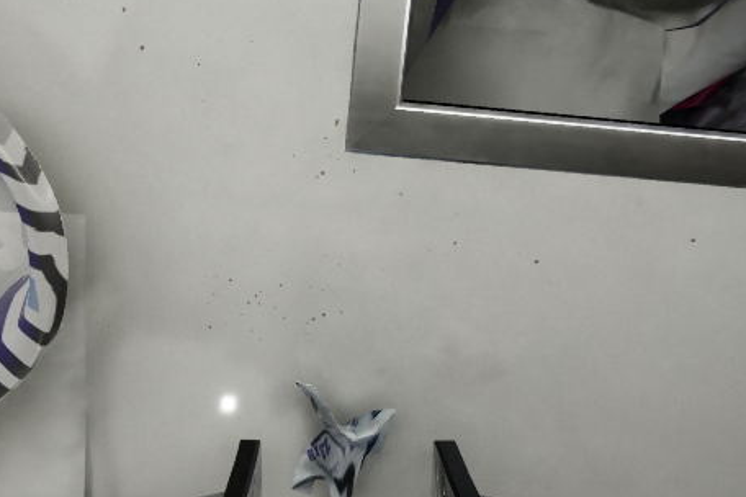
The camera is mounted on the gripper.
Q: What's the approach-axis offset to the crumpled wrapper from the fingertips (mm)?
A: 14
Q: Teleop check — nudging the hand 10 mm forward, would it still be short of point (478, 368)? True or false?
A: true
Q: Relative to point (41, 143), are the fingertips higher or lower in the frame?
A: lower
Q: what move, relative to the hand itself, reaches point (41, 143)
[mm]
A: left by 107, up by 107, forward by 23
